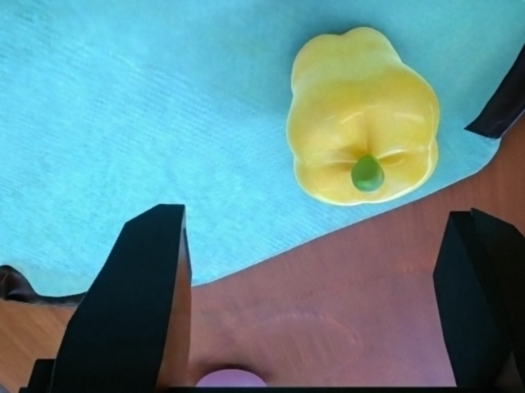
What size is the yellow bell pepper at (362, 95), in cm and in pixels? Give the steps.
Actual size ~ 5.9 cm
Edge pixels: (362, 27), (362, 202)
Apparent size = 202 - 27 = 175 px
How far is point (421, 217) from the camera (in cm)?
26.8
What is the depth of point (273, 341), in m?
0.328
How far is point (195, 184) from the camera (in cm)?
24.9
